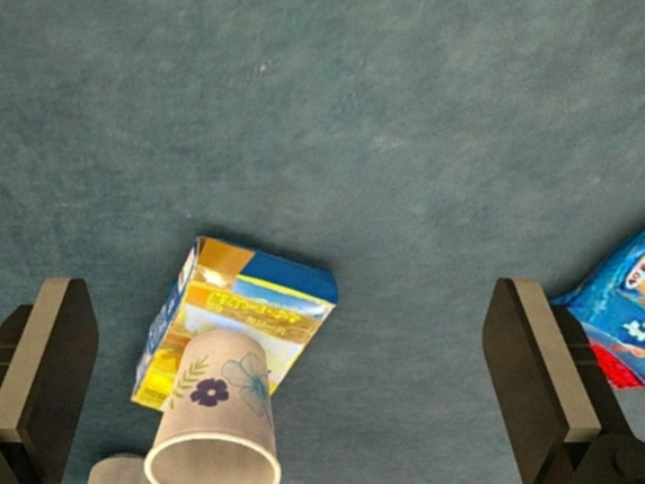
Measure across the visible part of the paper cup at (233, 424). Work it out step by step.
Actual span ≈ 6.4 cm
Endpoints: (168, 401), (275, 439)
Span in the image = √((275 − 168)² + (439 − 401)²) = 114 px
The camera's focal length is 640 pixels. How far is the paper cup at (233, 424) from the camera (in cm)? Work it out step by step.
Depth = focal length × actual span / span in the image = 640 × 6.4 / 114 = 35.9 cm
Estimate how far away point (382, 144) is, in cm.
34.6
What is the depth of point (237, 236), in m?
0.388
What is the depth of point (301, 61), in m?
0.315
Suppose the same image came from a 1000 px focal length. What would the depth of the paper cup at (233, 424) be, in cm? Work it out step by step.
Depth = focal length × actual span / span in the image = 1000 × 6.4 / 114 = 56.1 cm
